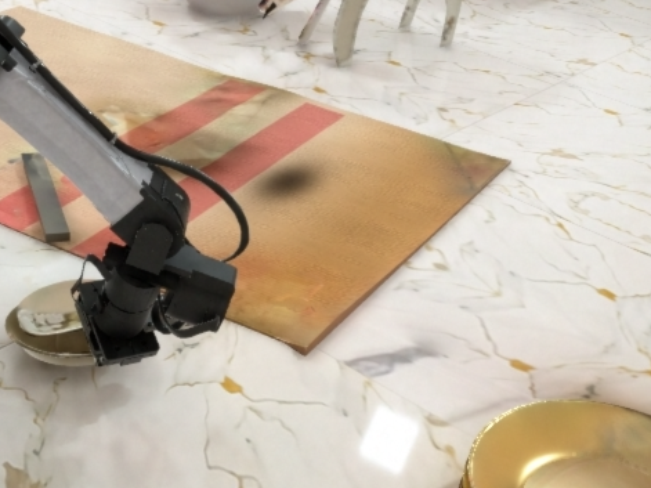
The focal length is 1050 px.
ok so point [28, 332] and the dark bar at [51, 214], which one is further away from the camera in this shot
the dark bar at [51, 214]
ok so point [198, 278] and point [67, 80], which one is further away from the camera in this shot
point [67, 80]
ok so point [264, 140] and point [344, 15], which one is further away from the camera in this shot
point [344, 15]
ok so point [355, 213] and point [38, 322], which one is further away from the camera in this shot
point [355, 213]
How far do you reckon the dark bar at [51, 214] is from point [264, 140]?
0.48m
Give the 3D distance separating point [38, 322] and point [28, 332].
0.03m
